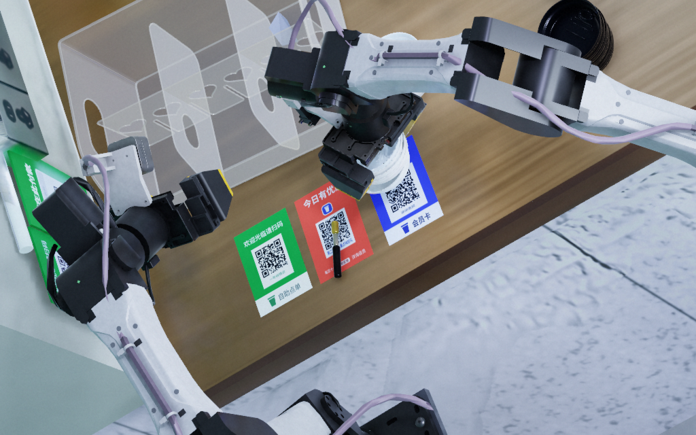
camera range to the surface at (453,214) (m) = 3.0
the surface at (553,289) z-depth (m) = 3.3
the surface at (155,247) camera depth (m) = 2.7
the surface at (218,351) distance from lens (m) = 3.1
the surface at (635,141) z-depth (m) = 2.6
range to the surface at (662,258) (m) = 3.3
